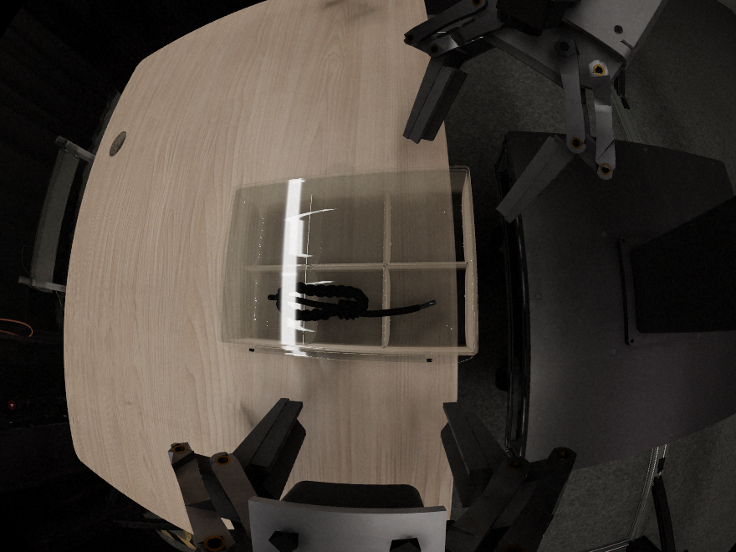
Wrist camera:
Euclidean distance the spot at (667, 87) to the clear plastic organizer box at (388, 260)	1741 mm.
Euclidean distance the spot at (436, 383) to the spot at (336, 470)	113 mm.
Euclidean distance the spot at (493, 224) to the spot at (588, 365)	559 mm.
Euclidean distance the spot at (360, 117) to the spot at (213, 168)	170 mm.
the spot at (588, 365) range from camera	363 mm.
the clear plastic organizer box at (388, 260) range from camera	188 mm.
